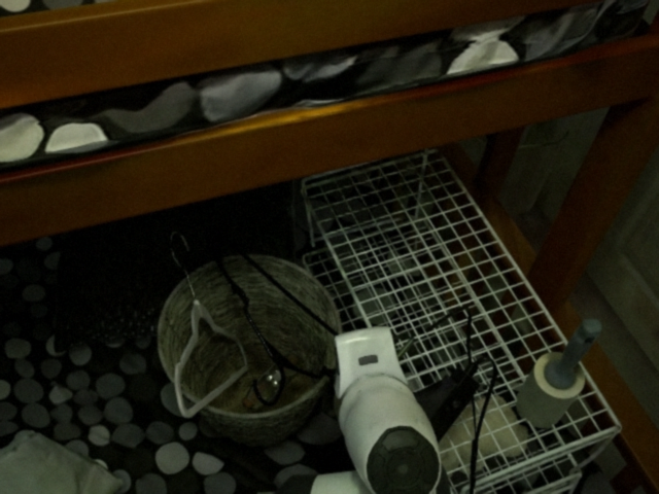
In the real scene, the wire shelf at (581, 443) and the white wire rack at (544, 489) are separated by 0.185 m, point to point.
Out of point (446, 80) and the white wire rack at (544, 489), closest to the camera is point (446, 80).
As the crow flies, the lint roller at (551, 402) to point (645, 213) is 1.504 m.
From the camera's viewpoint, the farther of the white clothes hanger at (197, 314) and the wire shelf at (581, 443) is the white clothes hanger.
